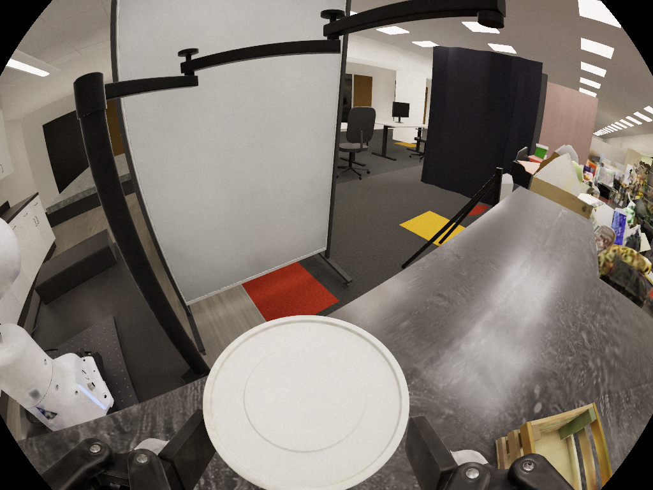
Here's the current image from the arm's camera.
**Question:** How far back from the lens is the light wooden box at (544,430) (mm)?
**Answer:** 149

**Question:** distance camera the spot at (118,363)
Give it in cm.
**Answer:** 40

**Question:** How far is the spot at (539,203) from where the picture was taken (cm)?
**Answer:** 71

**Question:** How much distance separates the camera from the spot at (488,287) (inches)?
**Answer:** 15

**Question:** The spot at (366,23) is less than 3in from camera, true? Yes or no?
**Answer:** no

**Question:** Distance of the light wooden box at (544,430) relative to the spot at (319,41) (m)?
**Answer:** 0.57

